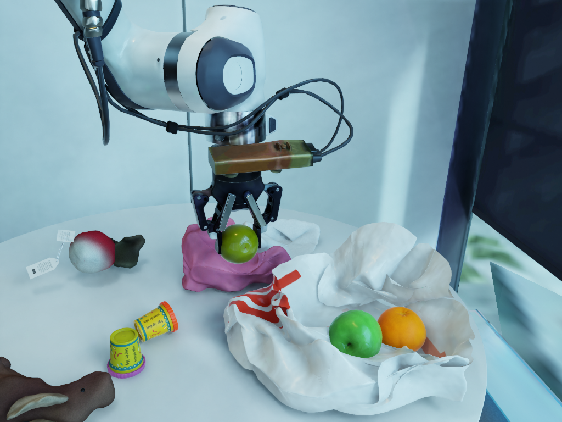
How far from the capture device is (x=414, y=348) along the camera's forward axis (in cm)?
67.9

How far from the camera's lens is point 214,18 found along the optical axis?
575 mm

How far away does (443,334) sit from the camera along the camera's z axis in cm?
68.1

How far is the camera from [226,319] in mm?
747

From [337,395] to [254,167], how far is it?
301 millimetres

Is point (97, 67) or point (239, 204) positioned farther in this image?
point (239, 204)

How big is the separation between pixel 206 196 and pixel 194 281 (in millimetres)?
241

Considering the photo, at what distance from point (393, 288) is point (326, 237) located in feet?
1.226

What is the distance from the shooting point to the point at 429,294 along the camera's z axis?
0.709 metres

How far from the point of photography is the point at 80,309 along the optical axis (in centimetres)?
79.5

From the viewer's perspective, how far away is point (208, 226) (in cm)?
69.6

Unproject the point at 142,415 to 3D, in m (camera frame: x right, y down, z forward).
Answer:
(-0.174, 0.257, 0.581)

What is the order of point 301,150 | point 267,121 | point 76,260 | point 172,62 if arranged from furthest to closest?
point 76,260
point 267,121
point 301,150
point 172,62

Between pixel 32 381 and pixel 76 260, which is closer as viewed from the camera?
pixel 32 381

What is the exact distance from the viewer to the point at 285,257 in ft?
3.091

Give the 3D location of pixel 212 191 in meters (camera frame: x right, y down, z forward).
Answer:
(-0.102, -0.029, 0.684)

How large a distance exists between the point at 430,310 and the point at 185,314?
405mm

